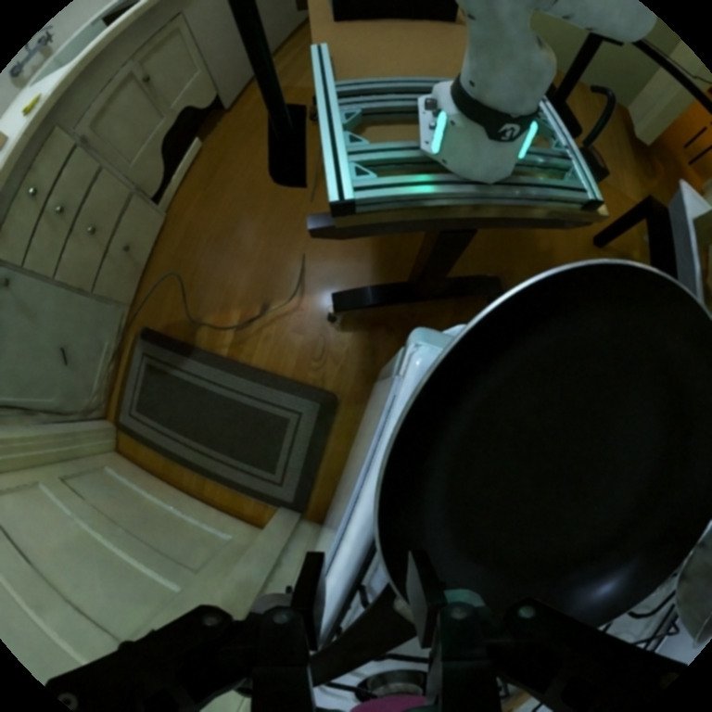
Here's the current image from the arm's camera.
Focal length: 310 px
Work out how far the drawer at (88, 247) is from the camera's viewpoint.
84.3 cm
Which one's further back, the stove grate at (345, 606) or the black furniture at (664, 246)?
the black furniture
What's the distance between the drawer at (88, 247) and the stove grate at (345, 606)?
135.6 cm
